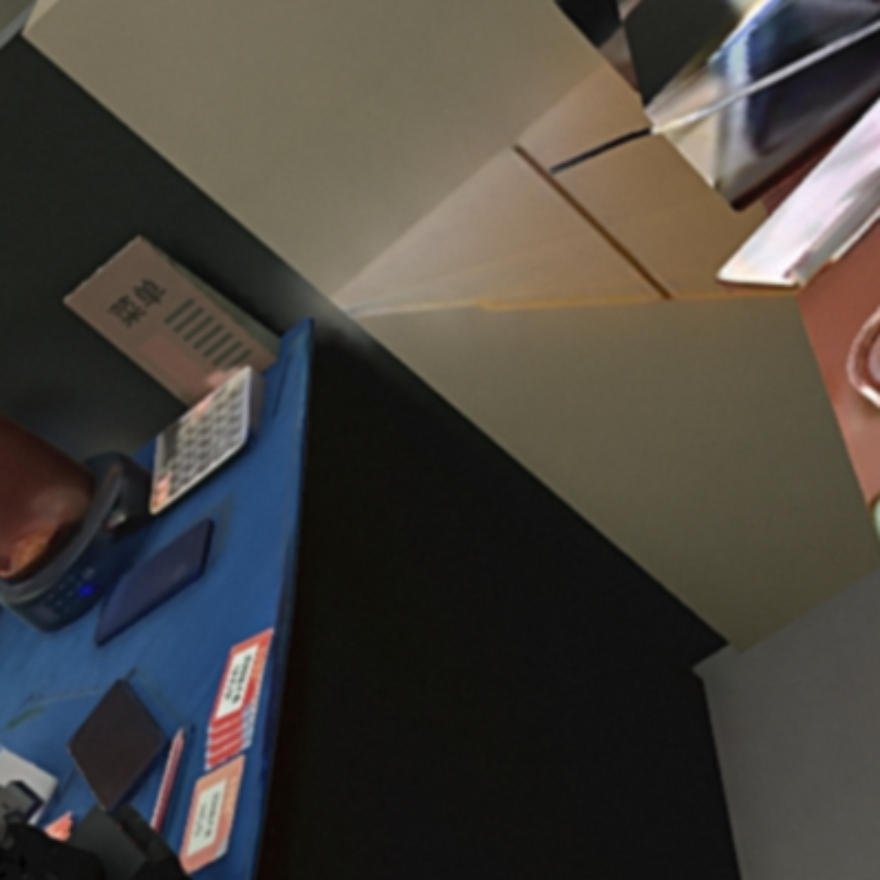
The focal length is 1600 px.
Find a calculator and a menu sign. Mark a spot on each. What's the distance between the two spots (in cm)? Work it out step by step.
Calculator: at (223, 422), depth ≈ 168.4 cm
Menu sign: at (137, 323), depth ≈ 171.5 cm
Gap in the image plane ≈ 14.5 cm
Depth gap = 171.5 - 168.4 = 3.1 cm
Straight-line distance = √(gap in the image plane² + depth gap²) = √(14.5² + 3.1²) = 14.8 cm
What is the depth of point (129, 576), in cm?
162.7
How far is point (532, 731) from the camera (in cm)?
169.8
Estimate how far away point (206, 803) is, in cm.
127.1
